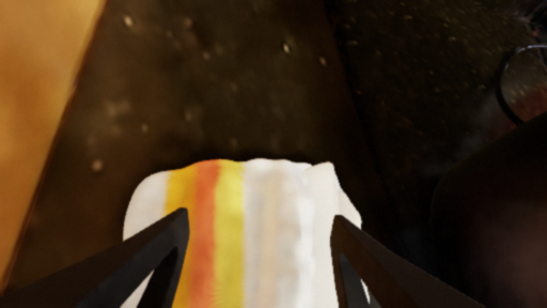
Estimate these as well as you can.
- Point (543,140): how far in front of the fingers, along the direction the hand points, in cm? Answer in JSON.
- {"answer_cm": 4.1}
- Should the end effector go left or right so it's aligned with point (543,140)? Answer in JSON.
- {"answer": "right"}
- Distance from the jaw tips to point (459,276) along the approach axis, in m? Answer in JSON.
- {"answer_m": 0.026}
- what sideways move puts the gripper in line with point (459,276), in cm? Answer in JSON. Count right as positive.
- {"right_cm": 11.4}
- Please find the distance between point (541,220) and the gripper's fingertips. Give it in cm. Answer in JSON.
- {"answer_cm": 12.8}
